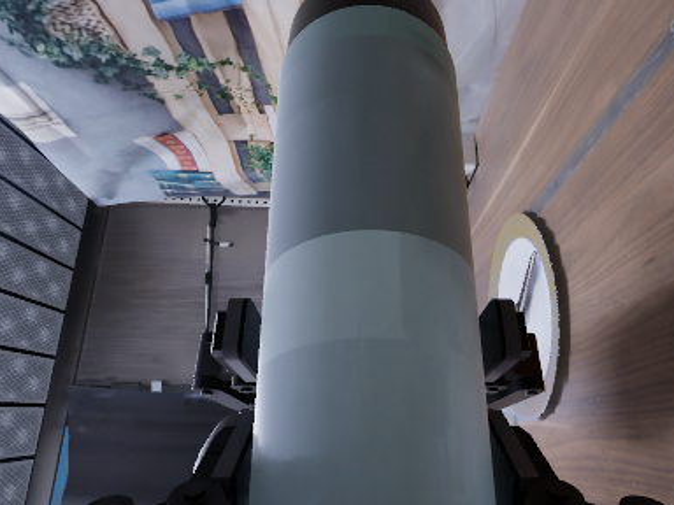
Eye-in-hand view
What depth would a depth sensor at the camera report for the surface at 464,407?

12.2 cm

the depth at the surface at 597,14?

41.0 cm

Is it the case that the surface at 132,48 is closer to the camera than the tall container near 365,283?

nope

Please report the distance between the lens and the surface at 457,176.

17.3 cm

